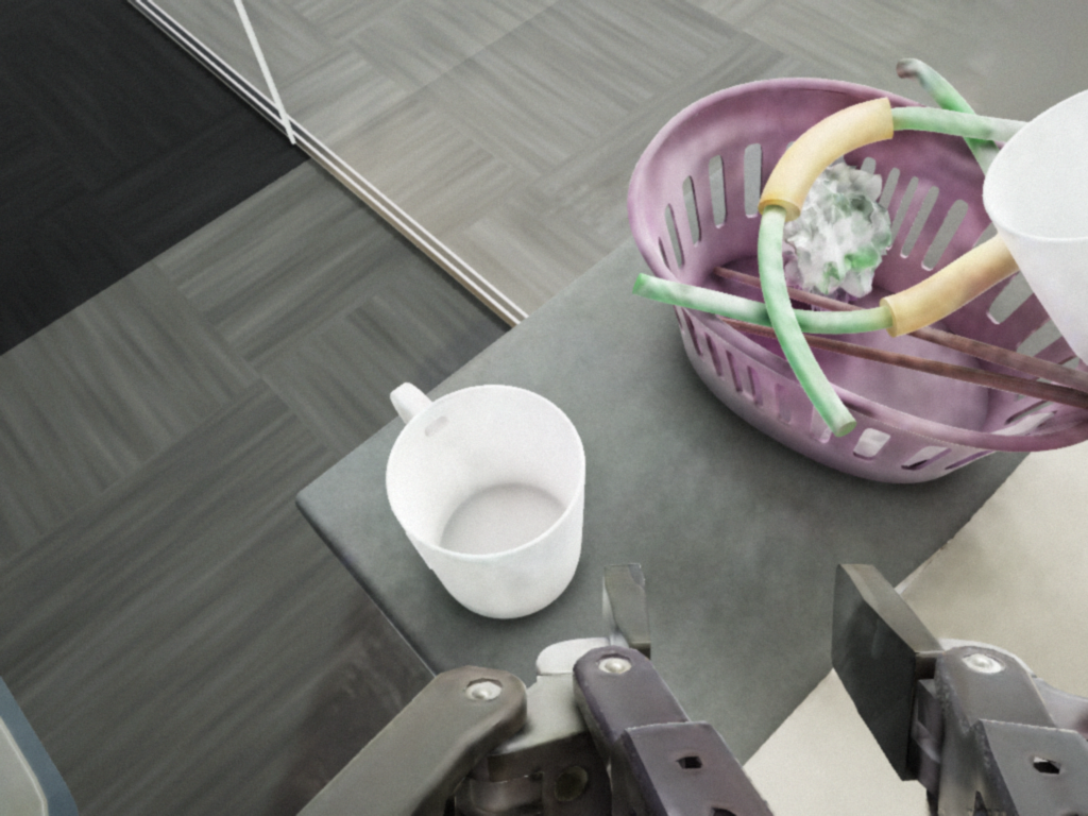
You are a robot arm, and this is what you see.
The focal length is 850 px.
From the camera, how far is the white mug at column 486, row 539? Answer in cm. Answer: The white mug at column 486, row 539 is at a depth of 38.7 centimeters.
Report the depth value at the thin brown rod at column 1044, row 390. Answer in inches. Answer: The thin brown rod at column 1044, row 390 sits 12.6 inches from the camera.
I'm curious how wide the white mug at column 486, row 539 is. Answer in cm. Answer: The width of the white mug at column 486, row 539 is 7.2 centimeters.
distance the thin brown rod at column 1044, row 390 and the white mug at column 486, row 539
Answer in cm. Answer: The actual distance between the thin brown rod at column 1044, row 390 and the white mug at column 486, row 539 is close to 23.4 centimeters.
